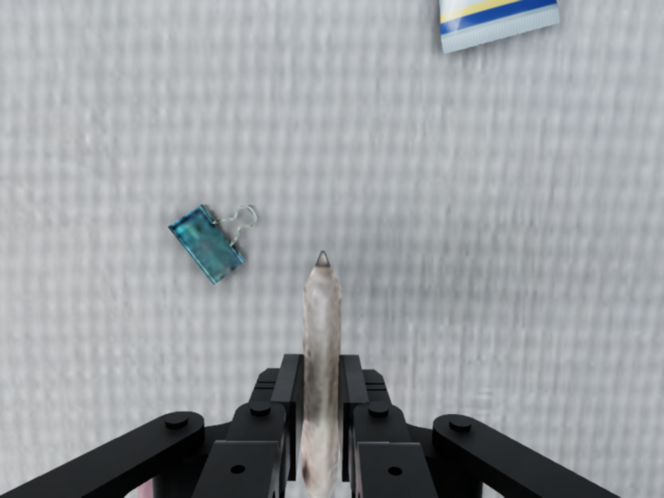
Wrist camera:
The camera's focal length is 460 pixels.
the spot at x=444, y=22 range from camera	7.7in
the spot at x=154, y=459 vs the spot at x=201, y=94 nearer camera	The spot at x=154, y=459
the beige pen at x=317, y=427 camera depth	5.8in
spatial distance the beige pen at x=317, y=427 to the spot at x=444, y=22	6.7in
